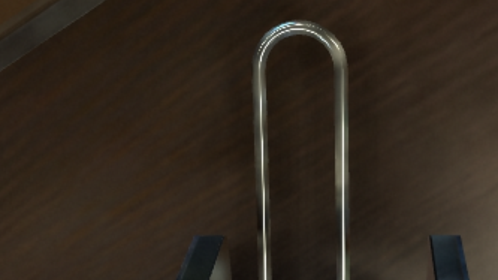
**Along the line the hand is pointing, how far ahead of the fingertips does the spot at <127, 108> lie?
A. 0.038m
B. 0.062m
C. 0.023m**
A

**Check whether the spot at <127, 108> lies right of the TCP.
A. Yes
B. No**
B

